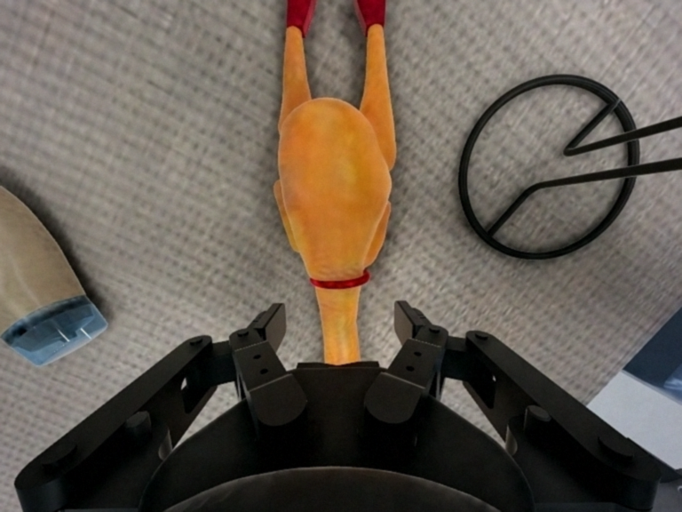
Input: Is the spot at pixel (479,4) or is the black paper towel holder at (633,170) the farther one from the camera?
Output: the spot at pixel (479,4)
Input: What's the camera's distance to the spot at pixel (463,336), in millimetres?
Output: about 187 millimetres
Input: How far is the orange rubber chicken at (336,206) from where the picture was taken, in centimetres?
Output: about 11.5 centimetres
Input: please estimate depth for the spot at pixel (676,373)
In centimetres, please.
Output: about 25.6 centimetres
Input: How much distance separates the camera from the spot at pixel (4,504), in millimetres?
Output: about 221 millimetres
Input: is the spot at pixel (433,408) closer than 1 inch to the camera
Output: no
